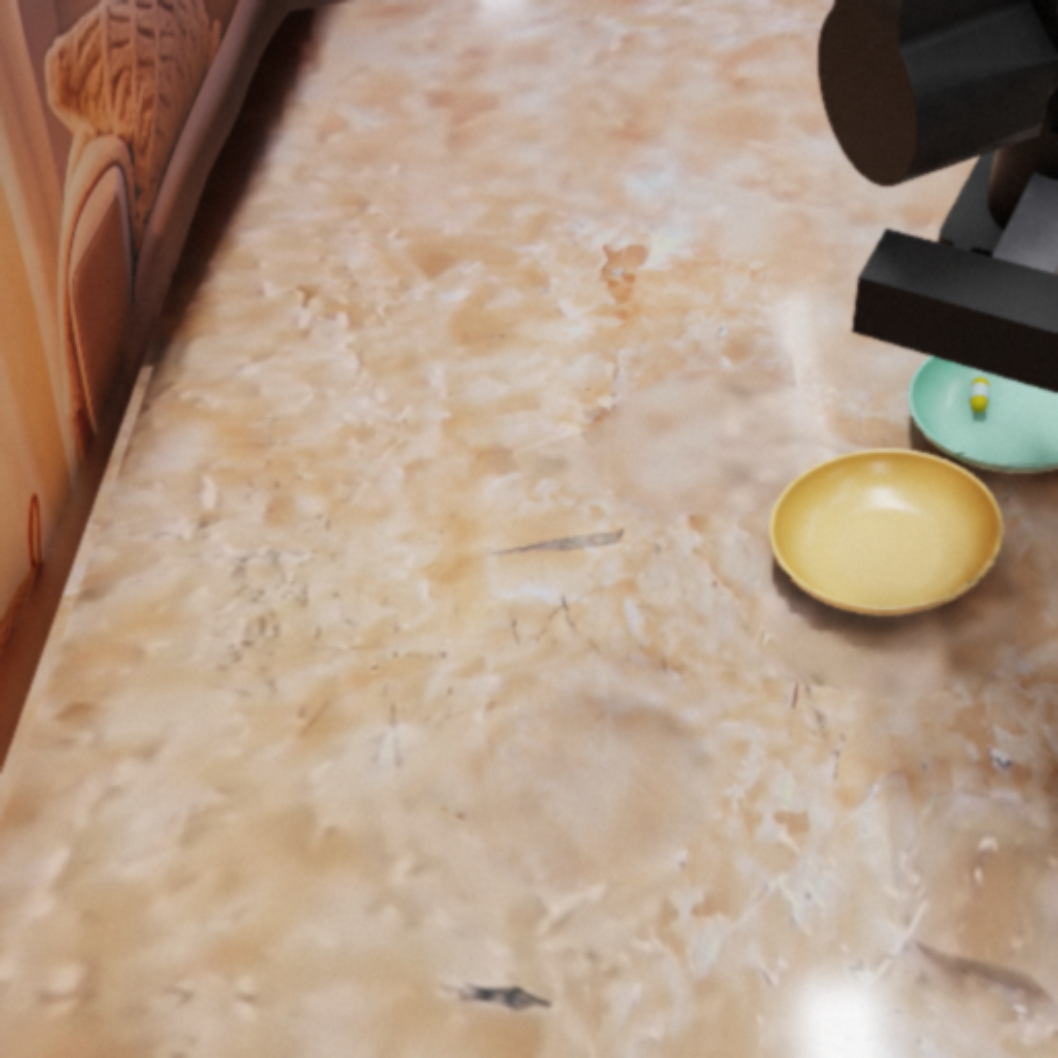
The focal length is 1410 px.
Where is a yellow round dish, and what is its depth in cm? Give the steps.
Location: (932, 544)
Opposite edges: (768, 532), (1003, 532)
Apparent size = 1003 - 768 = 235 px
Actual size ≈ 9.9 cm
Distance = focal length * actual size / apparent size = 1410 * 9.9 / 235 = 59.4 cm
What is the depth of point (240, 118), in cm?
104.9
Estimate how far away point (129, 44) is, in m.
0.762
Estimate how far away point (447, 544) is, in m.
0.681
